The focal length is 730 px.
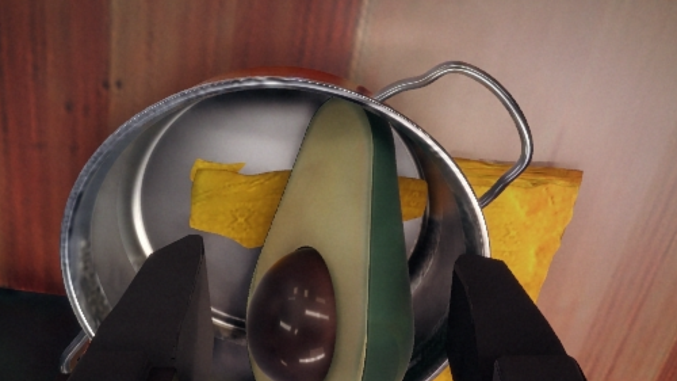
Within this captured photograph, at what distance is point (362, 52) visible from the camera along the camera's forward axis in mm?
182

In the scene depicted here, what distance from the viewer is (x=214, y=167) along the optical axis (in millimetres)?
188

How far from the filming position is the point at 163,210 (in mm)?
194

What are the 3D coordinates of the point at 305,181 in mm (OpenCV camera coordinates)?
(-8, -2, 180)

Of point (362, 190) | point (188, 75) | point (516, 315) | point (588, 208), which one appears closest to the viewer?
point (516, 315)

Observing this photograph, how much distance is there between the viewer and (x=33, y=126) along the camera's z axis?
189 mm

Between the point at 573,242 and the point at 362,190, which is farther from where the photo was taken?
the point at 573,242

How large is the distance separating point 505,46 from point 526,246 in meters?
0.057

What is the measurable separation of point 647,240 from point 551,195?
39mm

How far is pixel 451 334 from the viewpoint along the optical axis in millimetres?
156

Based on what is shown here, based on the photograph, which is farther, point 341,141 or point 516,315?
point 341,141

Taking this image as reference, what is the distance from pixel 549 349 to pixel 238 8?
10.5cm

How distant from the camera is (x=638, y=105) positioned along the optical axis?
0.626 ft

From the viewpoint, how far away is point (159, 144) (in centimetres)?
18.4

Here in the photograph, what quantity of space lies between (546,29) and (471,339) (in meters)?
0.085

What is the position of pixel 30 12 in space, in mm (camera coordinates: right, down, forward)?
(-74, -42, 174)

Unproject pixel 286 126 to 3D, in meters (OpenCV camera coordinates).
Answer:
(-0.013, -0.016, 0.183)

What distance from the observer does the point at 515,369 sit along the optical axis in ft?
0.395

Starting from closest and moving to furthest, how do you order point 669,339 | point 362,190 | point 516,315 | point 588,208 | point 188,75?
point 516,315
point 362,190
point 188,75
point 588,208
point 669,339

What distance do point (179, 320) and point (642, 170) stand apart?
5.27 inches

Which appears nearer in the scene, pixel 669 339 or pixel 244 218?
pixel 244 218

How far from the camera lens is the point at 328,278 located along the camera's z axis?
17.1 centimetres

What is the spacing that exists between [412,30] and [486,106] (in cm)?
2.9
